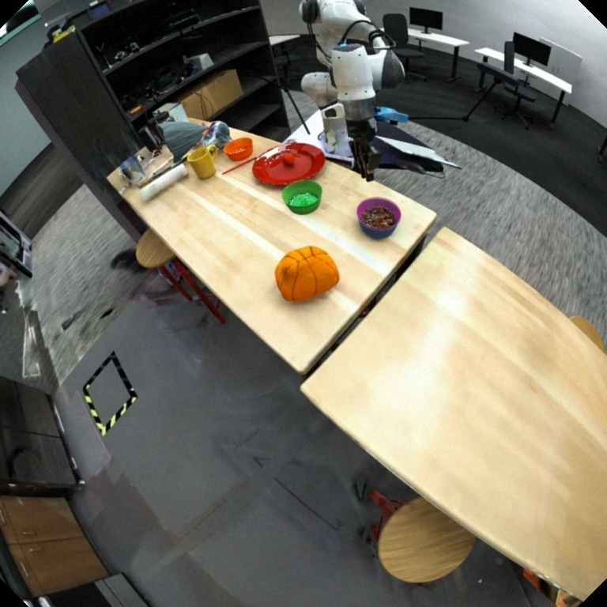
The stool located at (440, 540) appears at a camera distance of 23.2 inches.
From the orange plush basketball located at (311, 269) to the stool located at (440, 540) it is 35.9 inches.
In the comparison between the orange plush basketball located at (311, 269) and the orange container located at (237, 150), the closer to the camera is the orange plush basketball.
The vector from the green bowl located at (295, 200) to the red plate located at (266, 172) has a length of 7.7 inches.
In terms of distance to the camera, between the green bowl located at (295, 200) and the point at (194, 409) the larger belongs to the point at (194, 409).
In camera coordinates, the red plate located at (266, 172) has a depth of 36.0 inches.
